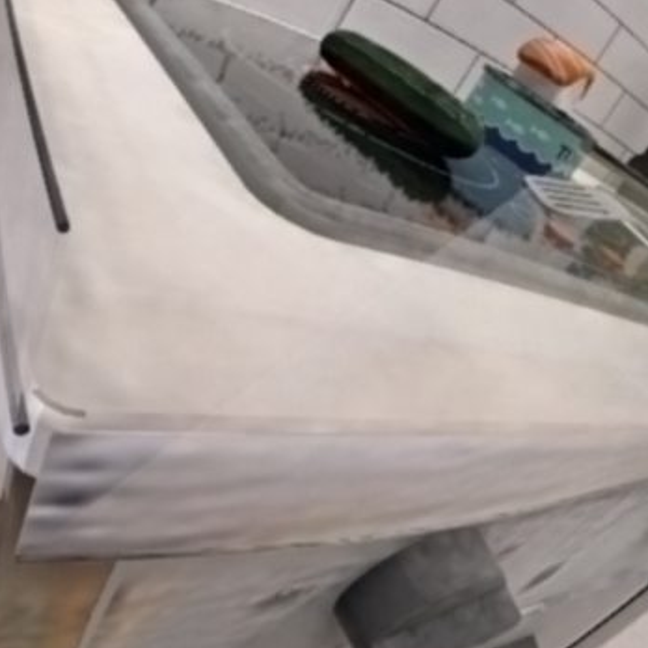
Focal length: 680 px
more distant: the point at x=211, y=315 or the green cucumber at pixel x=347, y=56 - The green cucumber at pixel x=347, y=56
distance from camera to the point at x=248, y=328 - 3 inches
the point at x=123, y=313 depth - 3 inches
sensor-to-point at x=196, y=280 distance - 3 inches
d(the point at x=123, y=313, the green cucumber at pixel x=347, y=56) - 7 inches
nearer item, the point at x=429, y=198 vs the point at x=196, y=209 - The point at x=196, y=209
point-to-point distance the point at x=429, y=198–the point at x=248, y=328 - 4 inches
